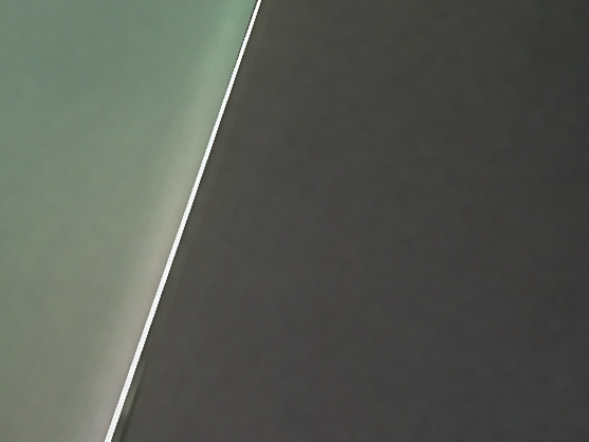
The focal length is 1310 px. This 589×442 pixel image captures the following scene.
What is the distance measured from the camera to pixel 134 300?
39.9cm

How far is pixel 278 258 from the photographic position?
38.8 cm

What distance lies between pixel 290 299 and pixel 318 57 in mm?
92

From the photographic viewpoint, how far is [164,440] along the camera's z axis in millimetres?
362

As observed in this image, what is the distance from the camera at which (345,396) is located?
0.358 meters

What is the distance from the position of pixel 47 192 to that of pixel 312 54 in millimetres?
99

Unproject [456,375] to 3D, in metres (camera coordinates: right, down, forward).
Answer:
(0.044, 0.042, 0.355)

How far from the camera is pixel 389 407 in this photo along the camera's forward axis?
1.161 feet

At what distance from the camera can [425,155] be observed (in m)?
0.399

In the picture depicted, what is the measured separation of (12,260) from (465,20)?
166 mm

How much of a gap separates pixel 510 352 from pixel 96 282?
0.431 feet

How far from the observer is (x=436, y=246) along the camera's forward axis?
1.246ft

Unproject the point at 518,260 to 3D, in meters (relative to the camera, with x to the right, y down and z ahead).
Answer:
(0.064, 0.011, 0.372)

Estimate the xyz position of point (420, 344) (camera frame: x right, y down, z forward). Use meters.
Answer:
(0.035, 0.034, 0.363)

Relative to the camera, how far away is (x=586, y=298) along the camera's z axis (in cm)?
36.1

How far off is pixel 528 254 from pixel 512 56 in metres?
0.074

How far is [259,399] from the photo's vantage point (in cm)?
36.3

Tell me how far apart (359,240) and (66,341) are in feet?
0.309
